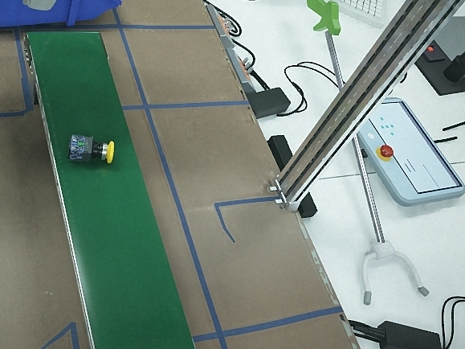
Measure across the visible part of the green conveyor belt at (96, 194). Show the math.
Real size ≈ 15.6 cm
Edges: (60, 205), (143, 180)
Size in the image = √((143 − 60)² + (205 − 180)²) = 87 px
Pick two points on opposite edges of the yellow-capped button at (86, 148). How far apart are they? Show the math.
Real size ≈ 7.8 cm
Edges: (69, 147), (113, 151)
Size in the image = √((113 − 69)² + (151 − 147)²) = 44 px
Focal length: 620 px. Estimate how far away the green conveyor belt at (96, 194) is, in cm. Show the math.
Distance = focal length × real size / size in the image = 620 × 15.6 / 87 = 111.2 cm
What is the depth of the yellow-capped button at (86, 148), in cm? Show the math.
Distance = focal length × real size / size in the image = 620 × 7.8 / 44 = 109.9 cm
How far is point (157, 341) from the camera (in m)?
0.94
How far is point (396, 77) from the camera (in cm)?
96.3
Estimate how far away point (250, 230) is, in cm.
119.5
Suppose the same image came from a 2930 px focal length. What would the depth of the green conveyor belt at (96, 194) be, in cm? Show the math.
Distance = focal length × real size / size in the image = 2930 × 15.6 / 87 = 525.4 cm
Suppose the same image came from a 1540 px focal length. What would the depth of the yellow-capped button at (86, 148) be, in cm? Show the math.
Distance = focal length × real size / size in the image = 1540 × 7.8 / 44 = 273.0 cm
